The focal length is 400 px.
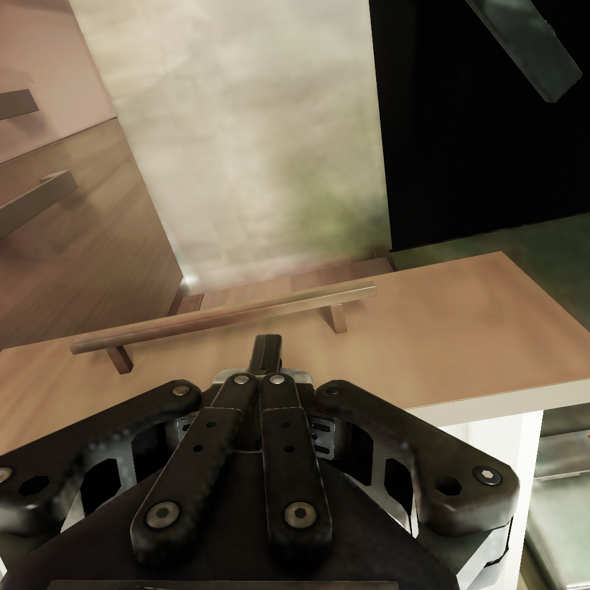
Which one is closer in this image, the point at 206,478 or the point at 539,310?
the point at 206,478

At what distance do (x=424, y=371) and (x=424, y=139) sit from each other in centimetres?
82.7

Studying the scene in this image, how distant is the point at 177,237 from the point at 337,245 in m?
0.42

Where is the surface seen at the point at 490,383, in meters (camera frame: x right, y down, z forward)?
(0.111, 0.050, 0.230)

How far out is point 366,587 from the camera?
68 mm

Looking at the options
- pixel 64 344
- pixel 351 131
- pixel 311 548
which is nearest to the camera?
pixel 311 548

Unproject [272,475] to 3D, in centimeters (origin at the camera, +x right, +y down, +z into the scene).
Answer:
(-0.5, 3.8, 8.5)

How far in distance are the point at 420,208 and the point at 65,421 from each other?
3.053 ft

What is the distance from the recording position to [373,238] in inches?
42.01

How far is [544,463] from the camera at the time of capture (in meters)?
0.47

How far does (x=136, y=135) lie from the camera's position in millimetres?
921

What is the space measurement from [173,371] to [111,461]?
19.4 centimetres

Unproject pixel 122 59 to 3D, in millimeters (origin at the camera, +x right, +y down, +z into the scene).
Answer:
(-359, -491, 842)

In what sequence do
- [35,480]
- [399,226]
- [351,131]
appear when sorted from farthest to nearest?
[399,226]
[351,131]
[35,480]

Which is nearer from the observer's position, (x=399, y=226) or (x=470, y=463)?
(x=470, y=463)

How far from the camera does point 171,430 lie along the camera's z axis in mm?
123

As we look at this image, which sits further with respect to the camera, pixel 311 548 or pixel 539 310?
pixel 539 310

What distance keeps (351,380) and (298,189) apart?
0.80m

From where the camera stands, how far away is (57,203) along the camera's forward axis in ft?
1.87

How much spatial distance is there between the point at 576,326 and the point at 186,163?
89.0cm

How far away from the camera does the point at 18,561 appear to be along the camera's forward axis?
0.243 ft

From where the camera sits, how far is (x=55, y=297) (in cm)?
52.7

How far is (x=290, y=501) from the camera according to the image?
79 mm
